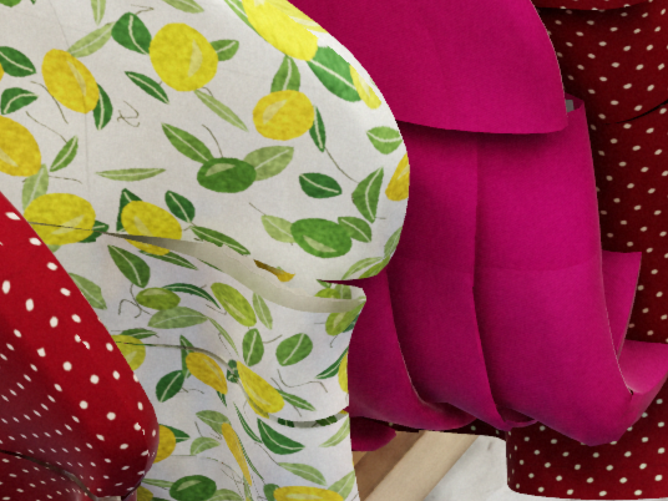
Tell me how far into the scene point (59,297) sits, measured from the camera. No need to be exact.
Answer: Point (59,297) has a depth from the camera of 76 cm.
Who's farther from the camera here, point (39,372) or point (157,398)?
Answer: Measured from the camera, the farther of point (39,372) and point (157,398) is point (157,398).
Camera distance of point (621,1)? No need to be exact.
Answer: Along the camera's viewing axis, point (621,1) is 89 cm out.
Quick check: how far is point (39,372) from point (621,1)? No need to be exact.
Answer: The distance from point (39,372) to point (621,1) is 28 cm.
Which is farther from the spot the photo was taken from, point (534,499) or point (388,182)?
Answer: Of point (534,499) and point (388,182), the one sitting further away is point (534,499).
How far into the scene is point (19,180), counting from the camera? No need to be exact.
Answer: The camera is separated from point (19,180) by 93 cm.
